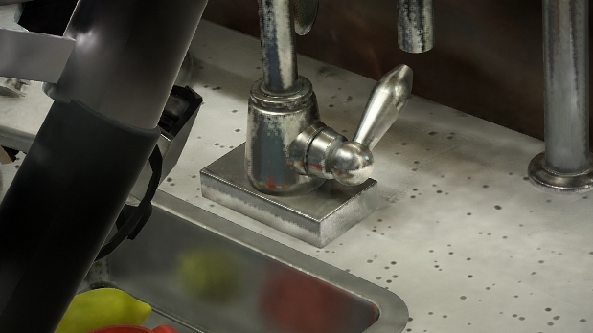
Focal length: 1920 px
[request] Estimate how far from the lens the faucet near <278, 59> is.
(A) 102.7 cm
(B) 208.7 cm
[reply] A
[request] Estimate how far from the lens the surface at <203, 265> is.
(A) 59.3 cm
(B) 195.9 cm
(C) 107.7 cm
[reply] C
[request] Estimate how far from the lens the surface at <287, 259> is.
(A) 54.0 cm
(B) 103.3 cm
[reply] B
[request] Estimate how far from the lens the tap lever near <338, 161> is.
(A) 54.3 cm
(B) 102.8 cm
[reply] B
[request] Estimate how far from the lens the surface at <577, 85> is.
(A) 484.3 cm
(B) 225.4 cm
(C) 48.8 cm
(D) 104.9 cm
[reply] D
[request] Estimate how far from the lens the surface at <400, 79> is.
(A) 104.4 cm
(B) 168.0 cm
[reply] A
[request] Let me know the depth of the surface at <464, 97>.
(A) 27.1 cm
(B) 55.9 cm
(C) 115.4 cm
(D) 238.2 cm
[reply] C
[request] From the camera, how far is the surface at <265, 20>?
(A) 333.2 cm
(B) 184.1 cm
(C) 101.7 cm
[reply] C
